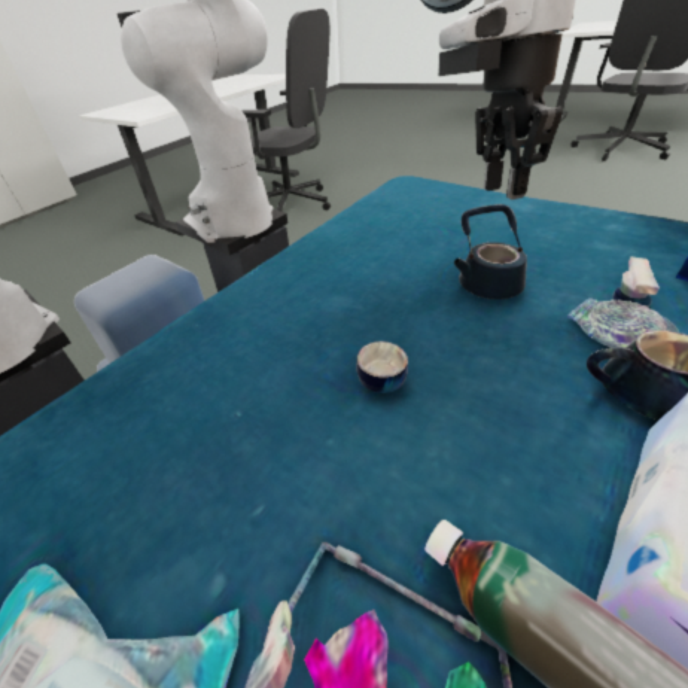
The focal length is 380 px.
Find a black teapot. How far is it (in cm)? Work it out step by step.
Position in the image: (499, 261)
Endpoints: (490, 205), (490, 298)
Apparent size = 298 − 205 = 93 px
Real size ≈ 14.7 cm
Depth = focal length × real size ÷ apparent size = 380 × 14.7 ÷ 93 = 60.1 cm
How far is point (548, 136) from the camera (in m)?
0.425
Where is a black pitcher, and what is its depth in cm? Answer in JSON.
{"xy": [675, 364], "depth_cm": 43.8}
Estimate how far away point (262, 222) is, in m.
0.814
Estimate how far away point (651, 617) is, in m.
0.246
